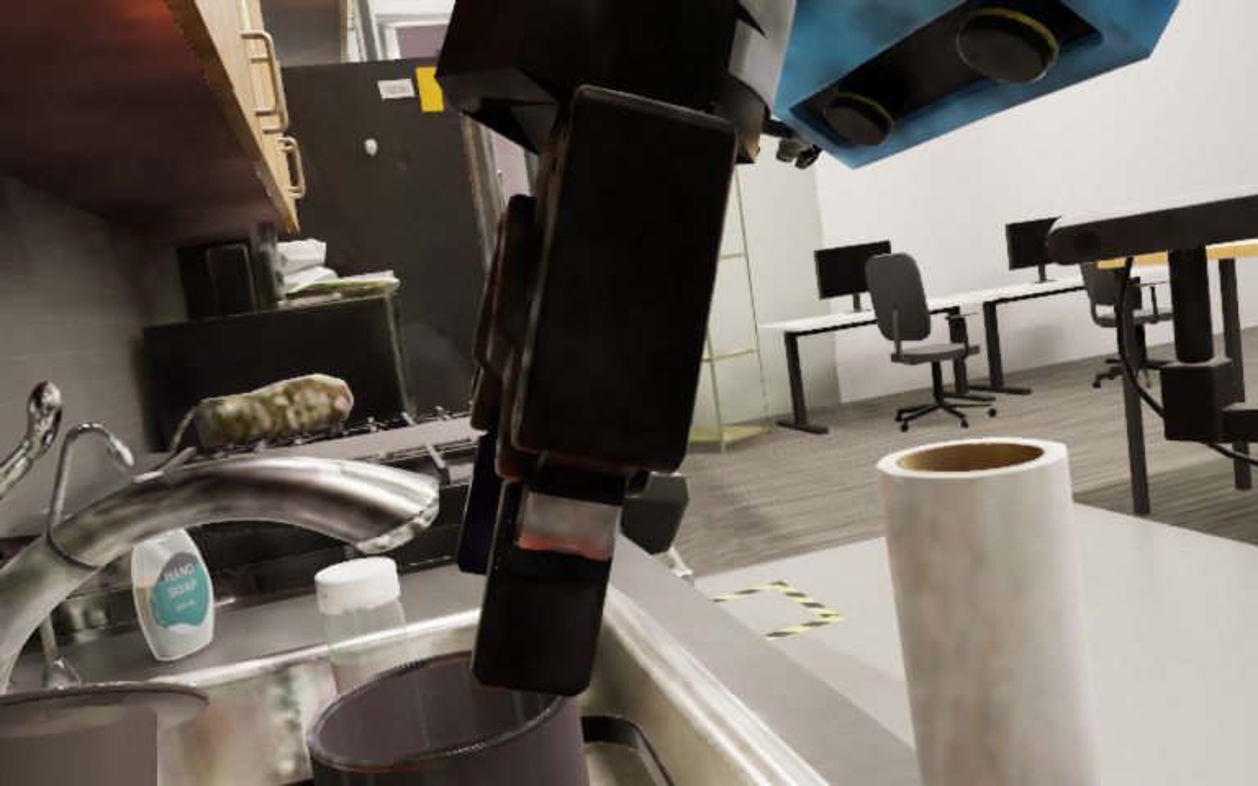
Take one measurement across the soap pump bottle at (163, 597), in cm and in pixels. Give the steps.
Physical span ~ 6.8 cm
Edges: (136, 607), (211, 582)
Span in pixels = sqrt((211 - 136)**2 + (607 - 582)**2) = 79 px
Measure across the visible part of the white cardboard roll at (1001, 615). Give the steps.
Physical span ~ 5.1 cm
Edges: (897, 627), (1084, 607)
Span in pixels = sqrt((1084 - 897)**2 + (627 - 607)**2) = 188 px
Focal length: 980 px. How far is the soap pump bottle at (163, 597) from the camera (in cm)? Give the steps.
Depth = focal length * physical span / span in pixels = 980 * 6.8 / 79 = 84.4 cm
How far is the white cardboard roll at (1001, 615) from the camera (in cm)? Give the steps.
Depth = focal length * physical span / span in pixels = 980 * 5.1 / 188 = 26.6 cm
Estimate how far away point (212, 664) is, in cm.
83.5
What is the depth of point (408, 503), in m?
0.503
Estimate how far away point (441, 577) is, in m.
1.008
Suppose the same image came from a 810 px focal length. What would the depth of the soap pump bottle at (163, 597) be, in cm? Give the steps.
Depth = focal length * physical span / span in pixels = 810 * 6.8 / 79 = 69.7 cm
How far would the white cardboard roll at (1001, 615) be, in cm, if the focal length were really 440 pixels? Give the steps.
Depth = focal length * physical span / span in pixels = 440 * 5.1 / 188 = 11.9 cm
